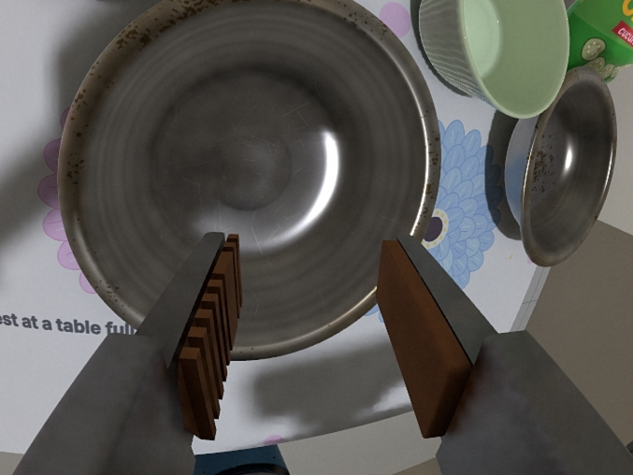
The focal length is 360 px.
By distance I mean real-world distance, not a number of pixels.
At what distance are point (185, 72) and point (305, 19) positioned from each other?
0.206 feet

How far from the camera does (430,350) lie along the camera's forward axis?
0.148ft

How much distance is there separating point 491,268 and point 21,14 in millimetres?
425

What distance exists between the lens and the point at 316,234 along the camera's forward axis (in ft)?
0.742

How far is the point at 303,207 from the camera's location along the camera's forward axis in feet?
0.727

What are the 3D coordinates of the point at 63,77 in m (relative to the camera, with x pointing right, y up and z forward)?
(-0.132, 0.083, 0.145)

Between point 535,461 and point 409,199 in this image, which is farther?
point 409,199

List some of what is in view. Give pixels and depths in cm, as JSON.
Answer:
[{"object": "steel bowl", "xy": [560, 172], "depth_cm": 33.1}, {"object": "green bowl", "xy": [475, 45], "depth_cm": 22.7}]

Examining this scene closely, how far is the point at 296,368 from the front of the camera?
28.6 cm

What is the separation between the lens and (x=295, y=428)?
0.319 meters

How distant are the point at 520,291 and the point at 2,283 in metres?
0.492

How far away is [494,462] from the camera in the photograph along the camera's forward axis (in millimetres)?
30

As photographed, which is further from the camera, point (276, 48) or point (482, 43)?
point (482, 43)

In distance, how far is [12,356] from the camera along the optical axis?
184 millimetres

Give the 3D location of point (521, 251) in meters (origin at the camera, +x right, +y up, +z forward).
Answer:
(0.223, -0.017, 0.355)

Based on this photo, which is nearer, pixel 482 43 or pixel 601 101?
pixel 482 43

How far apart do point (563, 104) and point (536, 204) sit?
4.22 inches

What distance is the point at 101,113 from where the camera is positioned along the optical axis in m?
0.117
